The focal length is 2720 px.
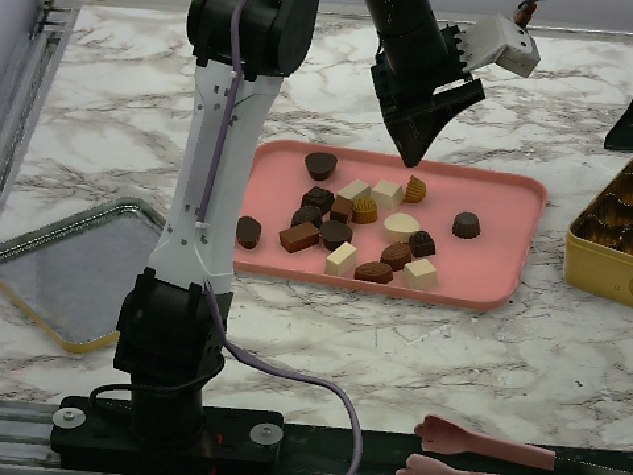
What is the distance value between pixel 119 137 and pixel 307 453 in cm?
54.8

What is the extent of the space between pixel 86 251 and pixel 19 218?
9.1 centimetres

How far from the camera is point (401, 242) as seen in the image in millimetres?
2668

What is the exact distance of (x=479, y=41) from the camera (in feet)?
8.550

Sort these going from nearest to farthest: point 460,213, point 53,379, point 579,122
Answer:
point 53,379 → point 460,213 → point 579,122

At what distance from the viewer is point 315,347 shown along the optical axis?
2.539 m

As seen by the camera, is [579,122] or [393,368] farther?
[579,122]

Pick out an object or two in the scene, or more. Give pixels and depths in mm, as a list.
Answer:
- dark oval chocolate (344,234): 2655 mm
- white square chocolate (394,195): 2716 mm

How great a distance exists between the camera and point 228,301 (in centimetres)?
236.1

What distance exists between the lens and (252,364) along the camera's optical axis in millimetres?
2320

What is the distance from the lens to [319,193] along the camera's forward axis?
2.708m

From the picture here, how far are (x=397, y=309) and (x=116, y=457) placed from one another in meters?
0.349

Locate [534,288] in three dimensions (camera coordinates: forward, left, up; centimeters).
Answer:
(261.6, -21.0, -4.9)

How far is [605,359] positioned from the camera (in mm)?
2526

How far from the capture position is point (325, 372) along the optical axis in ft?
8.228

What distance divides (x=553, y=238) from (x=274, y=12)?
0.521 meters

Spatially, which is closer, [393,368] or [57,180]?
[393,368]

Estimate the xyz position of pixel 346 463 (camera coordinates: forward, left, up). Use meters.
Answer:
(2.399, -0.026, -0.200)
